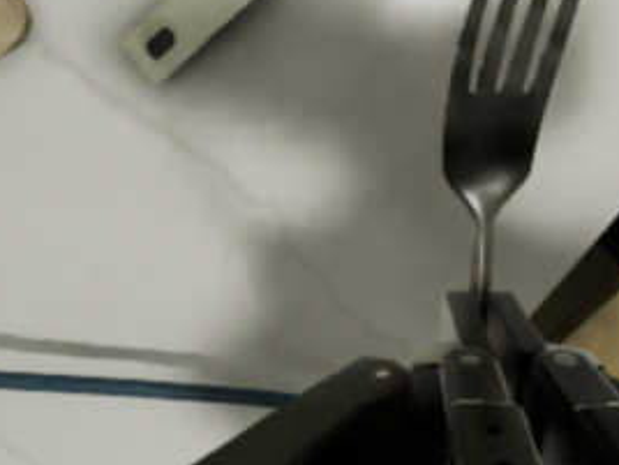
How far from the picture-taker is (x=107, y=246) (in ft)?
0.954

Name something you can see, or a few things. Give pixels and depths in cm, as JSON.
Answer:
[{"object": "metal fork", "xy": [476, 153], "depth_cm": 15.4}]

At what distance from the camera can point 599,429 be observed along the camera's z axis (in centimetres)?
9.1

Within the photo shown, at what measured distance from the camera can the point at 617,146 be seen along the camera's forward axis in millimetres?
252

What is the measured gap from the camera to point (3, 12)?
0.843ft

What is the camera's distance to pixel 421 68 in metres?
0.252

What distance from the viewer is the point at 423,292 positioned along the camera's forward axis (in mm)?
281

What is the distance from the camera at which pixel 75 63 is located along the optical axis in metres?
0.267
